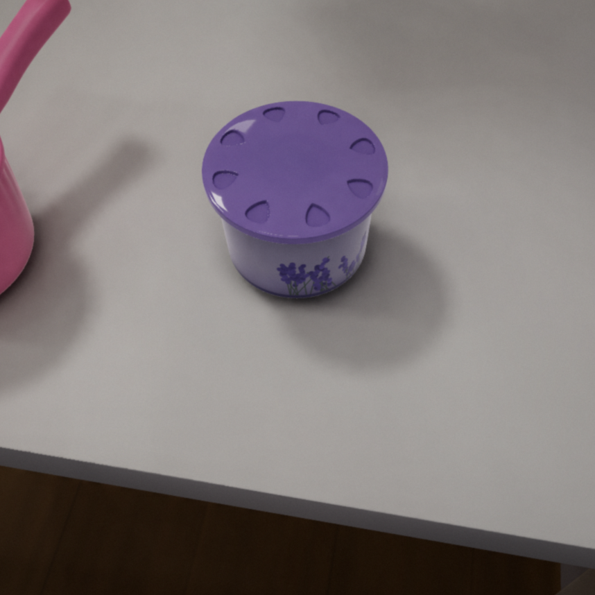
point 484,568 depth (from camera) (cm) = 98.5
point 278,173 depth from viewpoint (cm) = 29.9
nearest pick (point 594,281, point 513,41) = point 594,281
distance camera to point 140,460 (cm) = 29.2
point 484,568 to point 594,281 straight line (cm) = 75.8
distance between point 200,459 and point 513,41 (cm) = 30.0
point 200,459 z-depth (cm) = 29.1
